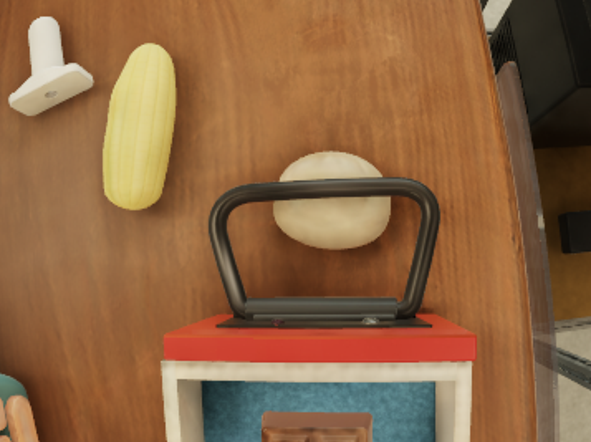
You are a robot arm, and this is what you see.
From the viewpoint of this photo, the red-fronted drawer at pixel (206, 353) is 18.2 cm away.
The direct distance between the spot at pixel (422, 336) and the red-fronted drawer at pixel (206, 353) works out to 7.6 cm.
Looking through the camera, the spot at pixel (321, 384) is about 21.8 cm away.
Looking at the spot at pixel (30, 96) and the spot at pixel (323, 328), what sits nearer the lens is the spot at pixel (323, 328).
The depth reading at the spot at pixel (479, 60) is 26.6 cm.
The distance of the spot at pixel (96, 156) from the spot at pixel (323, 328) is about 16.9 cm.
